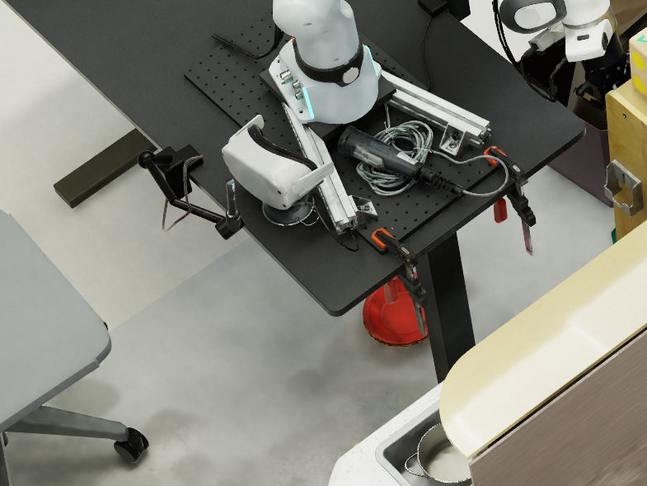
Which has more distance from the camera: the surface at (247, 420) or the white vr headset @ (250, 167)?
1: the surface at (247, 420)
2: the white vr headset @ (250, 167)
1: the surface at (247, 420)
Calculate the distance from the white vr headset @ (250, 167) to the grey cable @ (402, 128).
1: 0.32m
2: 0.52m
1: 0.32m
Tell me the distance between the camera and the grey cable @ (402, 128).
1: 3.05m
2: 4.71m
2: 4.71m
Depth to the surface at (159, 5), please.
1: 10.20m
2: 20.68m
3: 5.04m
3: 5.04m
what is distance of the surface at (516, 13) to the camera
1: 2.62m
2: 4.28m
2: 4.28m
Give the depth of the surface at (257, 370) relative to the camera.
1: 13.33m
2: 21.04m
3: 5.35m
4: 8.45m
3: 5.35m
